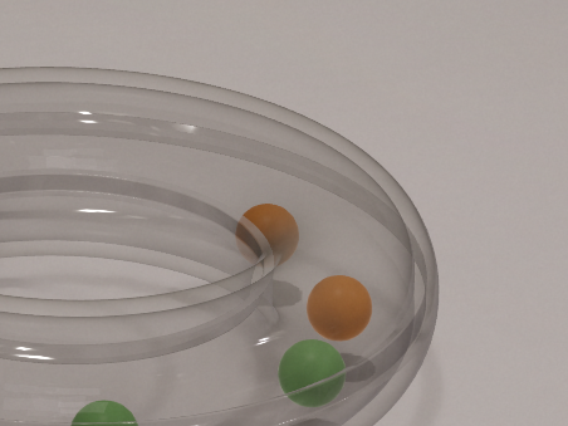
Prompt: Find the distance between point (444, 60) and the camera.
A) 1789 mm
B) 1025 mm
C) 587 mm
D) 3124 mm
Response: C

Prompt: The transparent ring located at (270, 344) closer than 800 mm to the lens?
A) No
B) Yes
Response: B

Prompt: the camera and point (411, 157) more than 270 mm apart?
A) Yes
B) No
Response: A

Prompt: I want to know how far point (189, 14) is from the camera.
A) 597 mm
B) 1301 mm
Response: A

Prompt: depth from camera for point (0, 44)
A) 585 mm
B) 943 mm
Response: A

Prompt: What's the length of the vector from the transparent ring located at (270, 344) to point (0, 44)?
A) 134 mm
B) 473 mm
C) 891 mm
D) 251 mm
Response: A

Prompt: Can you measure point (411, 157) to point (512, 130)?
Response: 17 mm.

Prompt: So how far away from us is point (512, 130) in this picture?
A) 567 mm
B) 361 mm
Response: A

